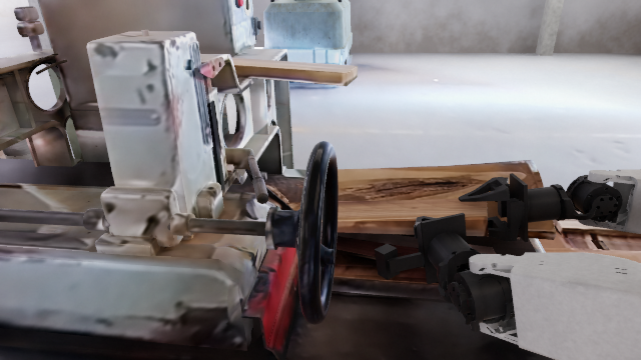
(1) Range to the plank at (294, 72)? [cm]
Solution: Around 78.1 cm.
(2) I'd like the distance from the camera to the spot at (221, 153). [cm]
Solution: That's 70.1 cm.
(3) What's the straight distance from the spot at (184, 96) over to the plank at (294, 72)? [cm]
Solution: That's roughly 27.4 cm.
(4) How far off is the spot at (40, 158) from the spot at (282, 287)? [cm]
Solution: Approximately 96.9 cm.
(5) Is the spot at (282, 287) farther from the camera than the spot at (40, 158)?
Solution: No
